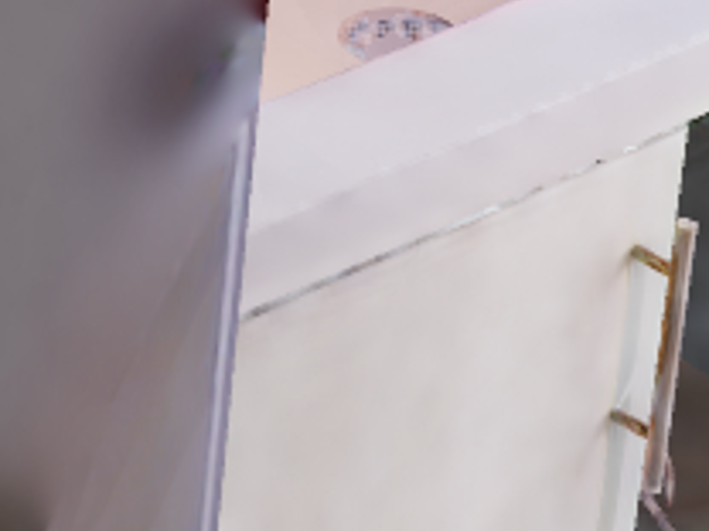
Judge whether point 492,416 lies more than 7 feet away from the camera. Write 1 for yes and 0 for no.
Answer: 1
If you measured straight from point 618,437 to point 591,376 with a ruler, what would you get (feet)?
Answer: 0.2 feet
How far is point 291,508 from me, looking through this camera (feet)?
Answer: 11.2 feet
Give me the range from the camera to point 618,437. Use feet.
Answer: 11.8 feet
